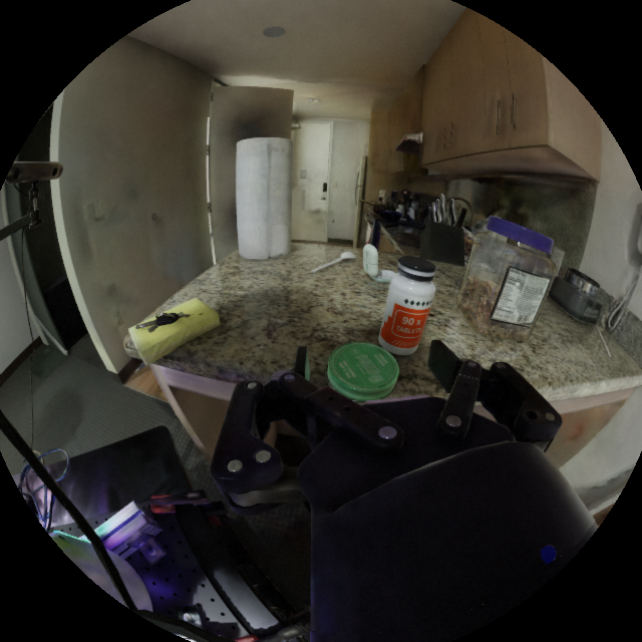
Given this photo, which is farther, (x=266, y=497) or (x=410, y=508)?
(x=266, y=497)

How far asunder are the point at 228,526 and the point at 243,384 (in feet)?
3.271

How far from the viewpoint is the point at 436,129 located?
1.135 meters

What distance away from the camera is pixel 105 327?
43.50 inches

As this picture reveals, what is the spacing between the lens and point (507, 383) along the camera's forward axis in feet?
0.309

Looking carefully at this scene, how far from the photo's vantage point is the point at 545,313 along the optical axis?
401mm

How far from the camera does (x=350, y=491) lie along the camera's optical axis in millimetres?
56

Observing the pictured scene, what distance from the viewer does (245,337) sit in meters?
0.279

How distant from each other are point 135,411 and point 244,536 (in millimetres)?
1006

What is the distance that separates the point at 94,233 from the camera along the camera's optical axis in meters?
0.897

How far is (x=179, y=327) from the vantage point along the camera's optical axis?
0.835ft

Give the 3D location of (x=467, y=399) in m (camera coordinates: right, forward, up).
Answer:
(0.059, 0.079, -0.032)

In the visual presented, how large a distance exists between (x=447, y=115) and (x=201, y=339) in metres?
1.716

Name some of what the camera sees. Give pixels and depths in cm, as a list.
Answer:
- clear snack jar (512, 281): 24.8 cm
- white paper towel roll (262, 200): 45.7 cm
- white pill bottle (412, 317): 23.5 cm

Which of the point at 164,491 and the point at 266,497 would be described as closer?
the point at 266,497

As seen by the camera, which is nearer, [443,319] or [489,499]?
[489,499]

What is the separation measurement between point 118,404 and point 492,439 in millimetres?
1831

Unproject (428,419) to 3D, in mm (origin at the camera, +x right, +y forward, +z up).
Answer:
(42, 81, -38)
